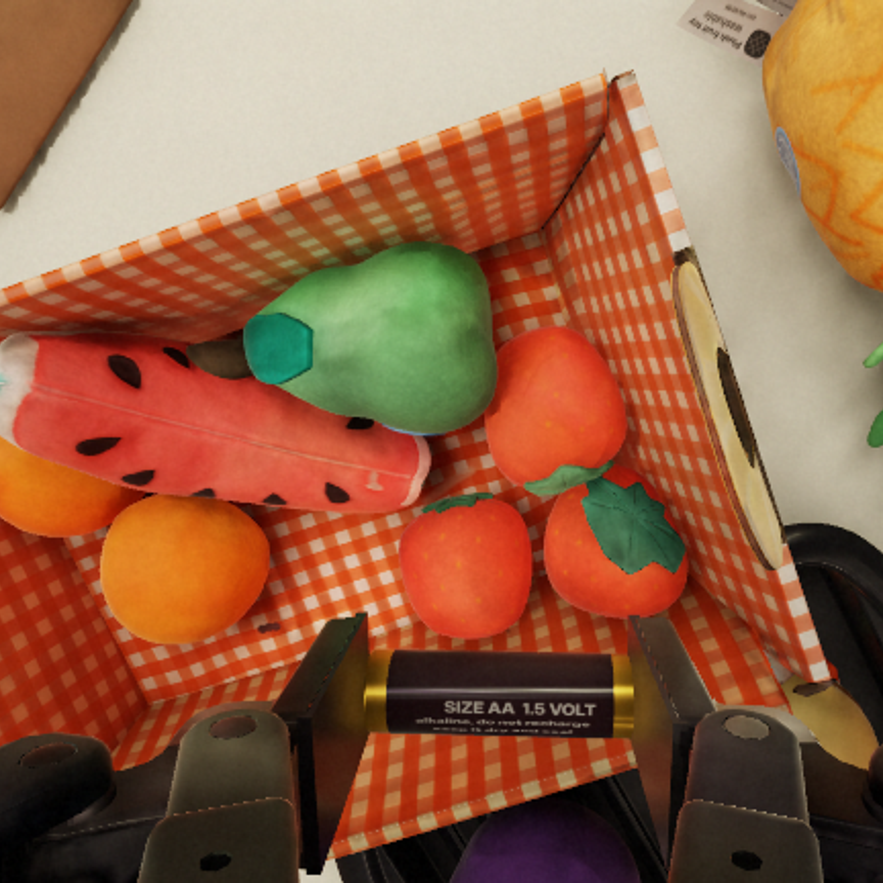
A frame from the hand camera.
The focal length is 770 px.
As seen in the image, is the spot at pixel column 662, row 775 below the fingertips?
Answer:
Yep.
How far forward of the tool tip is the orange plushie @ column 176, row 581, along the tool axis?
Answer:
0.109 m.
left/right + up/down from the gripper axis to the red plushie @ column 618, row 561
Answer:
Right by 0.033 m / down by 0.010 m.
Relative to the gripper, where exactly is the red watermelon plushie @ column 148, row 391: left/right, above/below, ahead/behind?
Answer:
Left by 0.105 m / up by 0.044 m / forward by 0.092 m.
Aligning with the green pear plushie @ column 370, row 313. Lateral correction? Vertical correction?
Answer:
Left by 0.040 m / up by 0.066 m.
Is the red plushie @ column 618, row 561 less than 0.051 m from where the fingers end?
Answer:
Nope.
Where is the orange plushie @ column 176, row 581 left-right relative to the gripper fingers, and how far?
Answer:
Left by 0.108 m.
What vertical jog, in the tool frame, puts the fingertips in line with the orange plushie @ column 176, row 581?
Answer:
Down by 0.019 m.
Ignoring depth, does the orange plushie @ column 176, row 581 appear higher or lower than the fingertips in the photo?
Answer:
Higher.
